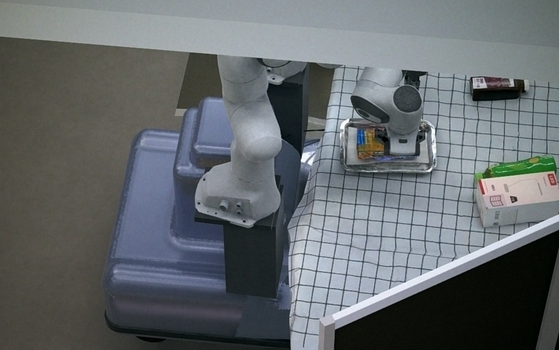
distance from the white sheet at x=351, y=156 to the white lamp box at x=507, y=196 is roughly 44 cm
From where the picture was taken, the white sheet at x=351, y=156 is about 439 cm away.
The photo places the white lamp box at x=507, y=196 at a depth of 421 cm.
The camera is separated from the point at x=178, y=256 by 463 cm.
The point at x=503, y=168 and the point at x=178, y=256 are 97 cm apart.
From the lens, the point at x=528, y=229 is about 298 cm away.
